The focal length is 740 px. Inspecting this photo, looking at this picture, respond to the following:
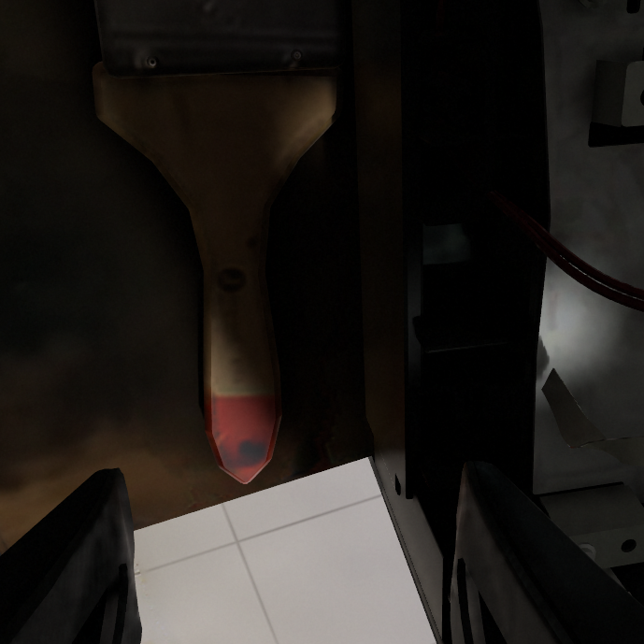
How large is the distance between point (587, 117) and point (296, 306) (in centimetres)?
11.2

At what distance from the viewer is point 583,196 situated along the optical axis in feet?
0.462

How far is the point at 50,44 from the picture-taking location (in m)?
0.185

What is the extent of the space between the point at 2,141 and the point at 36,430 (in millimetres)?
88

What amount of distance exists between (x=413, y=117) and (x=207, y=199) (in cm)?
7.0

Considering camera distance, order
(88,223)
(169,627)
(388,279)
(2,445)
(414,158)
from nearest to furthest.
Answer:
(414,158), (388,279), (88,223), (2,445), (169,627)

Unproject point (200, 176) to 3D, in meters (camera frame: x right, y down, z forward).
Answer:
(-0.032, -0.038, 0.193)

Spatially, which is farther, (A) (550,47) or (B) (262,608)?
(B) (262,608)

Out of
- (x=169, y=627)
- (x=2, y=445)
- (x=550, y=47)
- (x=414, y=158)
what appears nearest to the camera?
(x=550, y=47)

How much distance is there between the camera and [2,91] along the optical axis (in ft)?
0.615

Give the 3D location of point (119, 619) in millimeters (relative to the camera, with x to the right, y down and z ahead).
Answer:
(-25, 36, 91)

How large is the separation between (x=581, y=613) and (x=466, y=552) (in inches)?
0.99

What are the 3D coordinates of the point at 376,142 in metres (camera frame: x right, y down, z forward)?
(0.013, -0.043, 0.176)

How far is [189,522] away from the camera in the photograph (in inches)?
39.94

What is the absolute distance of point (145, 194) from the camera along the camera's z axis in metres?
0.204

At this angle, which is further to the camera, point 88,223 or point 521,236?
point 88,223

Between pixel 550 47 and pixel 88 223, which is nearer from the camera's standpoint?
pixel 550 47

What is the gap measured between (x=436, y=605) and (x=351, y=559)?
0.953 m

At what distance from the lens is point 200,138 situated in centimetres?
19.0

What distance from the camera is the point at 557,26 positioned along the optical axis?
0.127 m

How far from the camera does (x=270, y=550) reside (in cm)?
105.6

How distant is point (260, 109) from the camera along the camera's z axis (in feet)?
0.620
